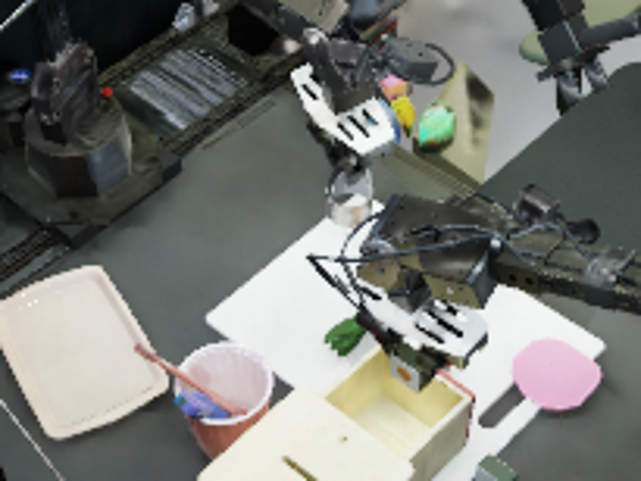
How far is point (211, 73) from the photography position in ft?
5.629

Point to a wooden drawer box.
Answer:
(314, 470)

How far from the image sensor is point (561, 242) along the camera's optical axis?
929 millimetres

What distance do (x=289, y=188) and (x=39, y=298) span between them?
0.348 metres

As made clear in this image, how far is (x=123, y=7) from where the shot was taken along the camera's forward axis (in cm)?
172.0

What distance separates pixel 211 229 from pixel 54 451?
360mm

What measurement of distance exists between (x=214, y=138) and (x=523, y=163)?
48.2cm

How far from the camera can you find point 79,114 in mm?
1447

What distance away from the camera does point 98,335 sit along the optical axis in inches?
55.09

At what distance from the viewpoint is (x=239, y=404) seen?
131.0 cm

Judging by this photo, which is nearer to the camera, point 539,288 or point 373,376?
point 539,288

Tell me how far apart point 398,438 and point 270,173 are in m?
0.439

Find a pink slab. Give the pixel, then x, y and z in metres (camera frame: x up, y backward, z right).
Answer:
(564, 385), at (-0.158, -1.333, 0.263)

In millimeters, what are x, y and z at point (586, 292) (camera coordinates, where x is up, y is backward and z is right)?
(-38, -891, 190)

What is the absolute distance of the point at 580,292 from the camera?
90.3cm

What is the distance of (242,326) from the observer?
1403 mm

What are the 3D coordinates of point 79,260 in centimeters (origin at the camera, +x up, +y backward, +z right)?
(-2.5, -148.3, -29.7)

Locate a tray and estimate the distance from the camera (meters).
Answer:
(70,323), 1.412 meters
